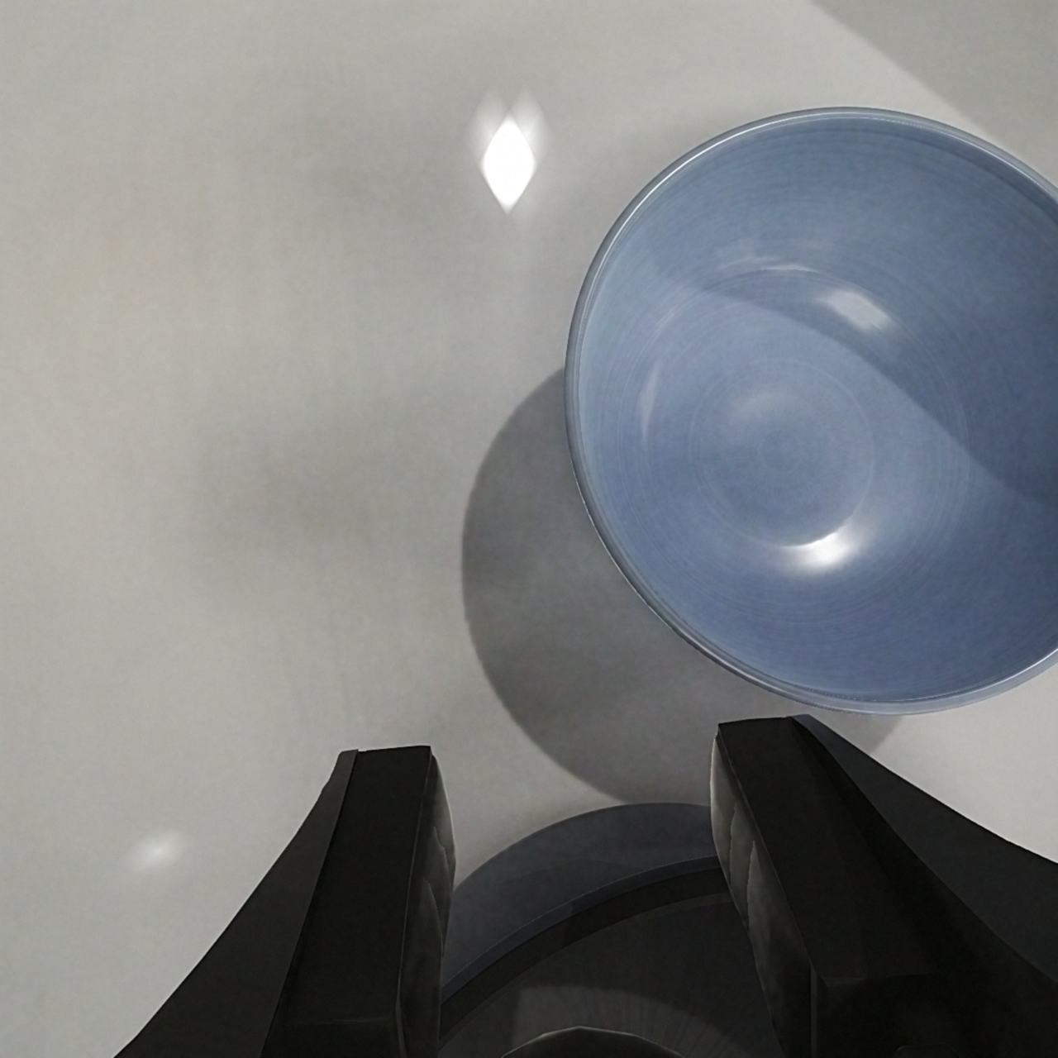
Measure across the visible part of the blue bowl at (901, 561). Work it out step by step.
Real size ≈ 13.1 cm
Edges: (810, 109), (810, 705)
Size in pixels = 705 - 109 = 596 px
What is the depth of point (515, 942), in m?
0.131
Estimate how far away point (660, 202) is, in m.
0.185
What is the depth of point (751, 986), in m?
0.208
